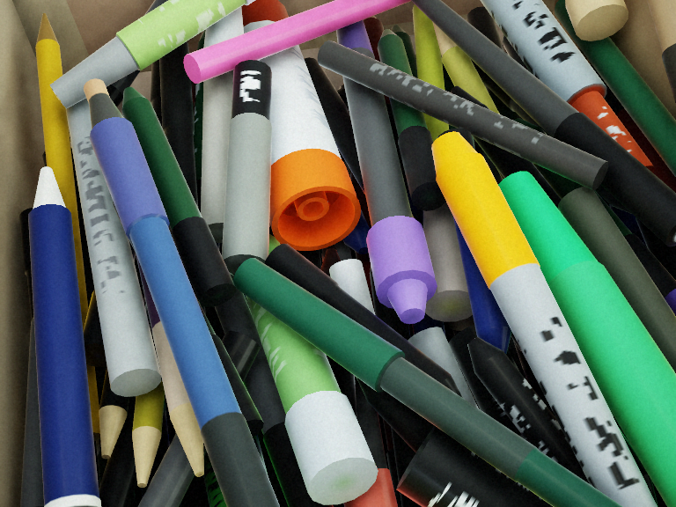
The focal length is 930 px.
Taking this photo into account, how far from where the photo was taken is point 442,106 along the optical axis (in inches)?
9.90

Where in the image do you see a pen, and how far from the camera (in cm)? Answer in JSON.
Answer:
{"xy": [67, 402], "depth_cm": 21.3}

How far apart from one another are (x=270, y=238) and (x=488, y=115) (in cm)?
6.7

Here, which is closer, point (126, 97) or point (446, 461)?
point (446, 461)

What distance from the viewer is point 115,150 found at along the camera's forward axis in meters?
0.236

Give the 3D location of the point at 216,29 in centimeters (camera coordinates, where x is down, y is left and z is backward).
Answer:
(-6.7, 3.6, -27.8)

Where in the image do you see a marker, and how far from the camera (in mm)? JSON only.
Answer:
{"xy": [161, 40], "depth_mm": 267}

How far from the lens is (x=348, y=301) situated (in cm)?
22.7

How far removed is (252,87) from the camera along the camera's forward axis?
259 mm

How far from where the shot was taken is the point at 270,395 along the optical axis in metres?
0.227

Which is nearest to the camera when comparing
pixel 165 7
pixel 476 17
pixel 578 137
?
pixel 578 137

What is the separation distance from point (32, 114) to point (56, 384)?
0.397ft

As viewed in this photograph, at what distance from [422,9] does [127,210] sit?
0.119 m

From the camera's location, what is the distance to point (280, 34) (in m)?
0.273

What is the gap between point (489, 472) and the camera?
202mm

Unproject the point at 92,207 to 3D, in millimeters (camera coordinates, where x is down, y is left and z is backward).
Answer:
(-12, 65, -246)

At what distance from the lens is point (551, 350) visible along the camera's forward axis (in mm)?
204

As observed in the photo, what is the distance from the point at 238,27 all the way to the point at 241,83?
0.030 m

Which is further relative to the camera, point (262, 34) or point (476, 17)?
point (476, 17)
